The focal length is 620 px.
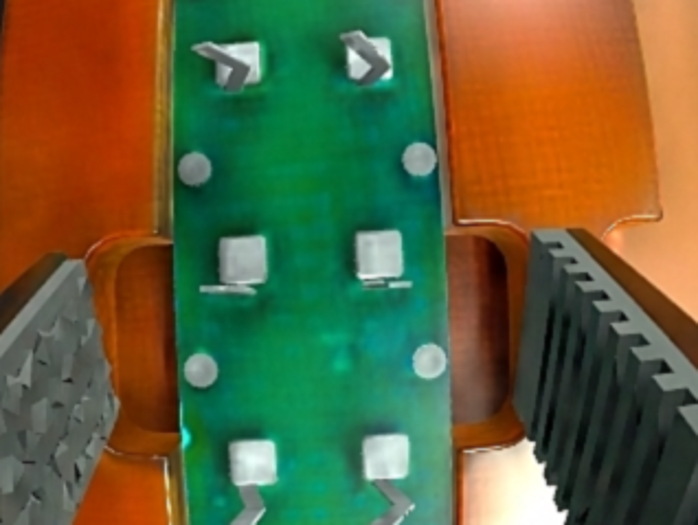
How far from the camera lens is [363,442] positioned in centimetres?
9.7

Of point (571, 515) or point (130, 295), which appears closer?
point (571, 515)

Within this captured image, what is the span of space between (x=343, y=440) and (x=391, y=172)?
44mm

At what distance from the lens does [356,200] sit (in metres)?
0.100

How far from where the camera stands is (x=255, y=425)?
9.8 cm

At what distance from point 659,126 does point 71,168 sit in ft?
0.378

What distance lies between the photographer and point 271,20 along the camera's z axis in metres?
0.101

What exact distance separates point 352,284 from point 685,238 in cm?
7.3

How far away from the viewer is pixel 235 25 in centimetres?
10.0

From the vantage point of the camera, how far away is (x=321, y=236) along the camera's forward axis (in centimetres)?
9.9

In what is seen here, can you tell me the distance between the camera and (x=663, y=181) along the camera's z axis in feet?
0.388

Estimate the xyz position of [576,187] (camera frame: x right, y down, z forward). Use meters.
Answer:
(0.038, -0.012, 0.099)

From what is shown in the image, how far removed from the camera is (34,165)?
9.6 centimetres

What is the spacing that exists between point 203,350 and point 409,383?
0.034m

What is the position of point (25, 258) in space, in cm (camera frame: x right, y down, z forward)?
(-5.4, 0.0, 9.6)

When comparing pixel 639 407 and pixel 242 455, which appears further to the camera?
pixel 242 455

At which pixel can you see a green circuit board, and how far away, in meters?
[319,172], 0.100 meters
